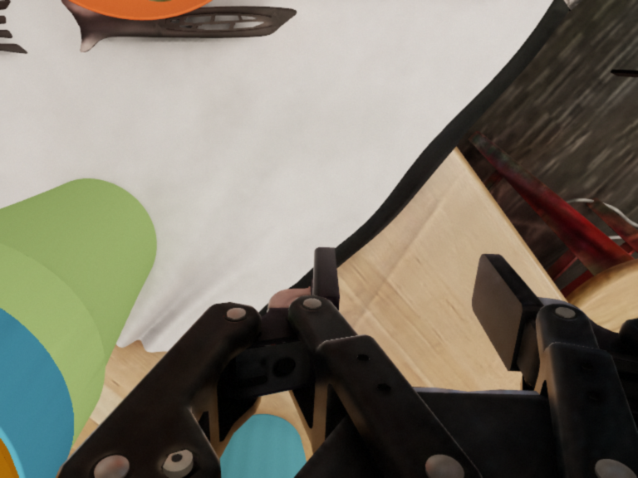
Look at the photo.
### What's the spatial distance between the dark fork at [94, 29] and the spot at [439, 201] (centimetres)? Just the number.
20.3

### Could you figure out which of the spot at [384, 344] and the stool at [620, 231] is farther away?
stool at [620, 231]

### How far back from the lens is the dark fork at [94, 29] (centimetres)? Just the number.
23.8

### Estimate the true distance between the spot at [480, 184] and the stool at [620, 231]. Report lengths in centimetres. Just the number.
114.7

